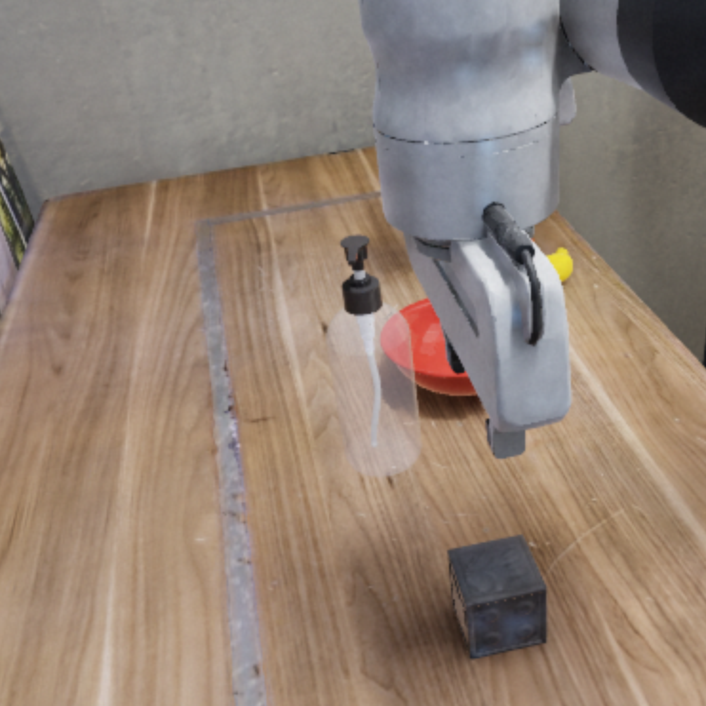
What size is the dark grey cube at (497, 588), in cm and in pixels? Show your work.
True span ≈ 7.6 cm
Opposite edges: (487, 541), (511, 650)
Span in pixels = √((511 - 487)² + (650 - 541)²) = 112 px
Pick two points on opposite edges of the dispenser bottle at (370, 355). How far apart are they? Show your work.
True span ≈ 6.7 cm
Opposite edges: (329, 362), (410, 349)
Span in pixels = √((410 - 329)² + (362 - 349)²) = 82 px
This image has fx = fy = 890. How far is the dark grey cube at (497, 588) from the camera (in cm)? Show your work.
Distance from the camera = focal length · true span / span in pixels = 890 · 7.6 / 112 = 60.4 cm
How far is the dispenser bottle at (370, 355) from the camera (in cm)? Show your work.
Distance from the camera = focal length · true span / span in pixels = 890 · 6.7 / 82 = 72.7 cm
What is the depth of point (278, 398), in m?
0.892
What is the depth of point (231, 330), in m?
1.019
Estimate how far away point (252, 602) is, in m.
0.666
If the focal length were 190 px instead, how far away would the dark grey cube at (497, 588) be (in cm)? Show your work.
Distance from the camera = focal length · true span / span in pixels = 190 · 7.6 / 112 = 12.9 cm
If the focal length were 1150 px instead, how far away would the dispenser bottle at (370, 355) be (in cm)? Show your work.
Distance from the camera = focal length · true span / span in pixels = 1150 · 6.7 / 82 = 94.0 cm
